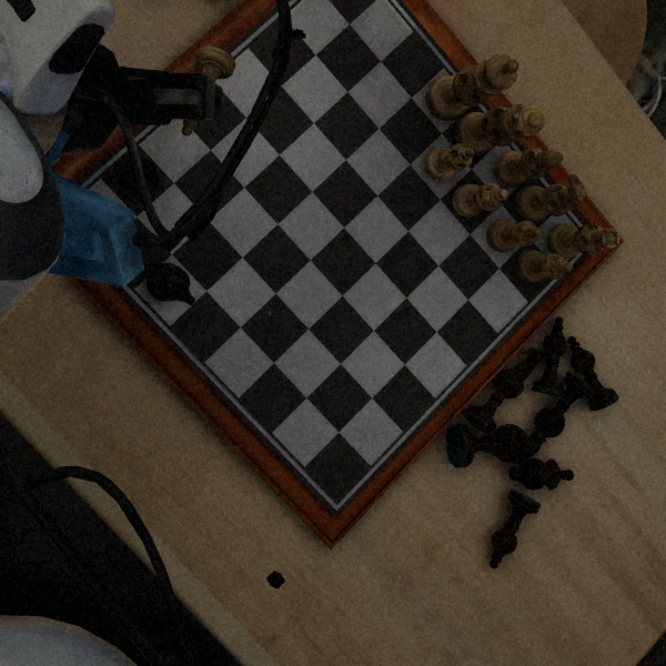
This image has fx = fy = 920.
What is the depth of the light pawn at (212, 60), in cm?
62.8
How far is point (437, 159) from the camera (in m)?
0.769
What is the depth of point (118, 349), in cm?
73.5
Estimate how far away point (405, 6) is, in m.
0.778
